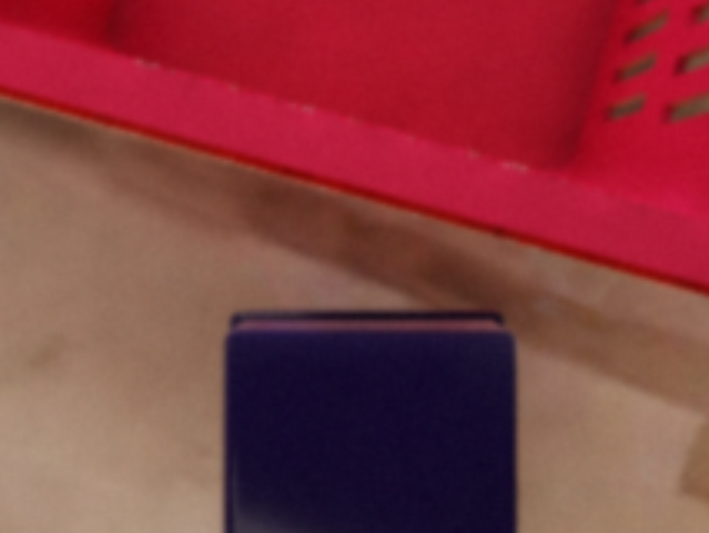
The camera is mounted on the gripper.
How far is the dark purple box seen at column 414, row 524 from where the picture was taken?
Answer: 89 millimetres.
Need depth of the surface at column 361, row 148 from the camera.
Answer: 89 millimetres.
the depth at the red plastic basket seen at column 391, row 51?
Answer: 144 millimetres.
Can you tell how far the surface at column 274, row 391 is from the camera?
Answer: 89 millimetres.
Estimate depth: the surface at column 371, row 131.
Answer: 89 millimetres.
